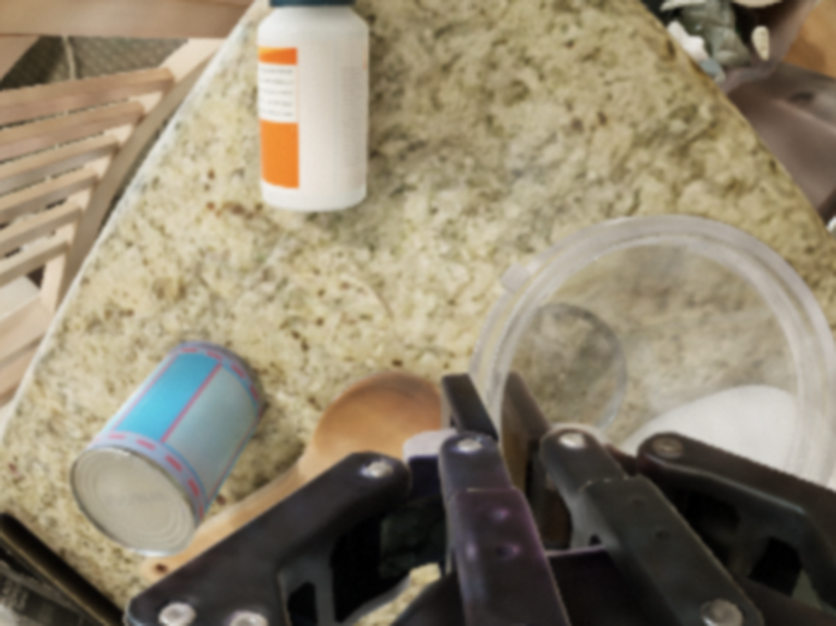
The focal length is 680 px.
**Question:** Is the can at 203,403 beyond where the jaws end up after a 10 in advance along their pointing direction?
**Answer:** No.

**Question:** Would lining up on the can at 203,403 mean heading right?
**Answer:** No.

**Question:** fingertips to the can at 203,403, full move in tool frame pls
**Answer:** 4.5 in left / 3.1 in down / 6.9 in forward.

